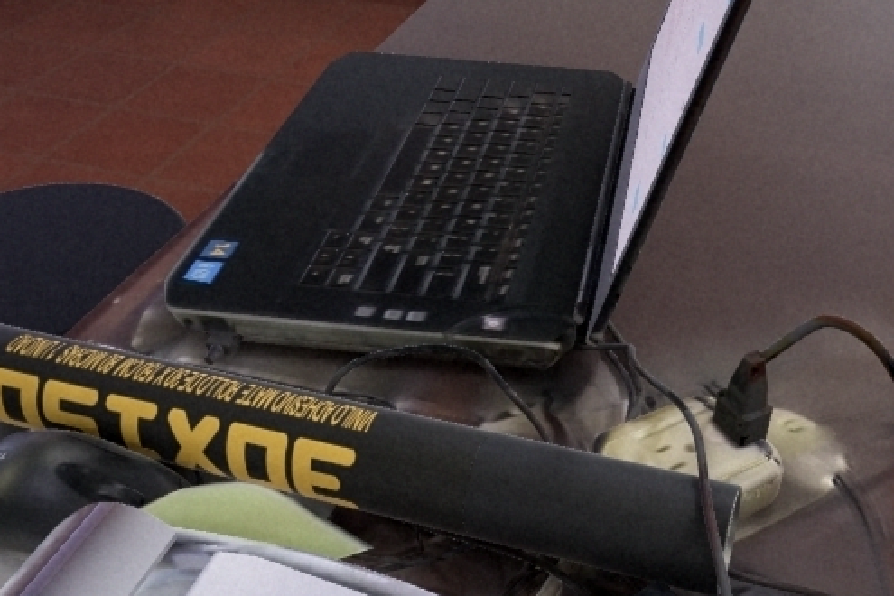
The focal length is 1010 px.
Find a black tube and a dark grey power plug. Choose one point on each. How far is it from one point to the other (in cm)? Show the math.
Black tube: pixel (318, 441), depth ~ 45.4 cm
Dark grey power plug: pixel (748, 391), depth ~ 48.0 cm
Offset across the image ~ 19.9 cm
Depth offset = 48.0 - 45.4 = 2.6 cm
Distance = sqrt(offset across the image**2 + depth offset**2) = sqrt(19.9**2 + 2.6**2) = 20.1 cm
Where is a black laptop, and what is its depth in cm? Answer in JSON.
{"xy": [320, 257], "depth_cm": 60.5}
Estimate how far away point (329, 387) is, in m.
0.517
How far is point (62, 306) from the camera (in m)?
1.071
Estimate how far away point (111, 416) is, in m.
0.479
